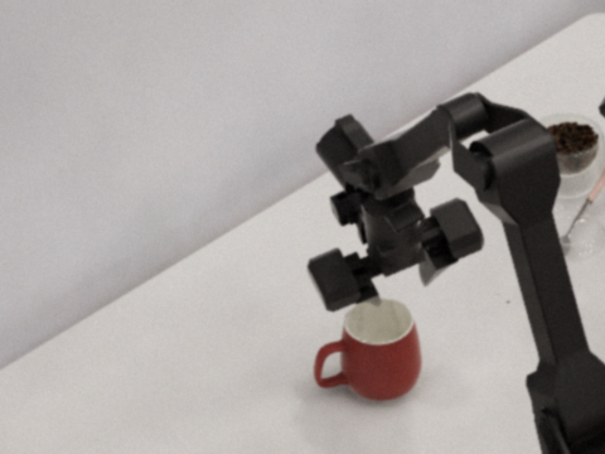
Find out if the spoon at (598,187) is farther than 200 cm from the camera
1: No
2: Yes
2
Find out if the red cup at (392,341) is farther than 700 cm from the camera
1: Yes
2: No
2
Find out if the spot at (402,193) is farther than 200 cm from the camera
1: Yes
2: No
1
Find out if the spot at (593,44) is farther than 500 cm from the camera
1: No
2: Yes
1
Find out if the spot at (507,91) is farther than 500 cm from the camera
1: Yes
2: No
2
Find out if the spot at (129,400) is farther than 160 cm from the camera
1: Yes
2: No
1
